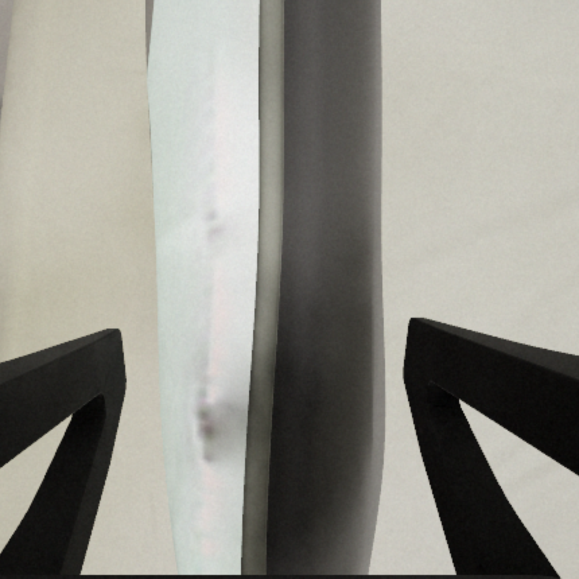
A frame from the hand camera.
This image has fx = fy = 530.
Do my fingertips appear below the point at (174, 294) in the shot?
Yes.
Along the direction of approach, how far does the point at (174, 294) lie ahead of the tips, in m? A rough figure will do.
I'd say 0.03 metres.
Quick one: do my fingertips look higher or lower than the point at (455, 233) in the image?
The fingertips are lower in the image.
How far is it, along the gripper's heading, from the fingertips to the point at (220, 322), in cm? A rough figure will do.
It's 1 centimetre.
